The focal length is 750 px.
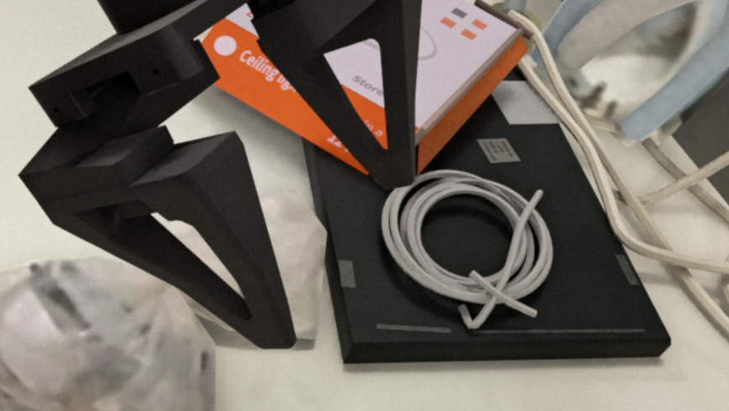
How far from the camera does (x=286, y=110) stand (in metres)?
0.49

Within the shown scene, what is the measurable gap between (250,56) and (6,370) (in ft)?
0.79

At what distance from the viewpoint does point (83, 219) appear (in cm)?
20.4

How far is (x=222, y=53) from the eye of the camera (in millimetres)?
488

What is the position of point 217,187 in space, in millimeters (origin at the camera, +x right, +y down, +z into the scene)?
(-35, -4, 179)

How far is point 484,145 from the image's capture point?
0.53 metres

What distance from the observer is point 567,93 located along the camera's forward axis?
1.910 ft

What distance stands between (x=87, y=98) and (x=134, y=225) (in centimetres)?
3.9

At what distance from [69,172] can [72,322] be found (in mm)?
170

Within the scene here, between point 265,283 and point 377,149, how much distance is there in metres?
0.10

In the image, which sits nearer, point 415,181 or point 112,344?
point 112,344

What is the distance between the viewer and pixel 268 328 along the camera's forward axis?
223 mm

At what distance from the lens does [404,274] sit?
432 millimetres

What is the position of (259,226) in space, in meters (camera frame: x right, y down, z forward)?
(-0.028, 0.006, 0.198)

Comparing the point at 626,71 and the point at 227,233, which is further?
the point at 626,71

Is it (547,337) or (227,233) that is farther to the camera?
(547,337)

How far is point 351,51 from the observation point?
0.48 m

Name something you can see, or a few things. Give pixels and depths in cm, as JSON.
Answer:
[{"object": "grey coiled cable", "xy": [453, 181], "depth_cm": 48.2}, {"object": "cream cord", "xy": [576, 125], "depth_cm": 56.8}]
